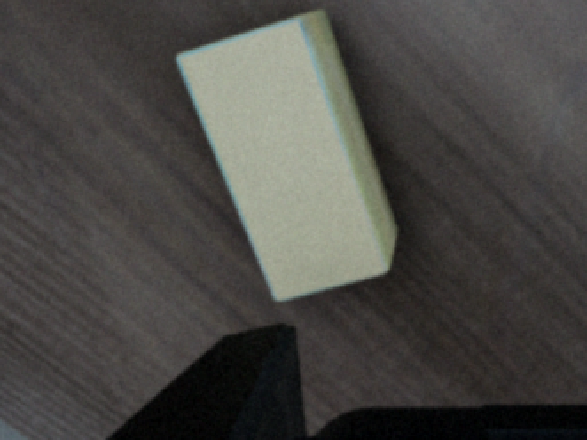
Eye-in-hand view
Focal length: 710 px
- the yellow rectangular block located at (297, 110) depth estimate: 155 mm
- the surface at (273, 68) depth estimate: 153 mm
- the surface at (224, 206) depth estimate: 199 mm
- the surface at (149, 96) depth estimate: 193 mm
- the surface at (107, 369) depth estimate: 224 mm
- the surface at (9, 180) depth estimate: 209 mm
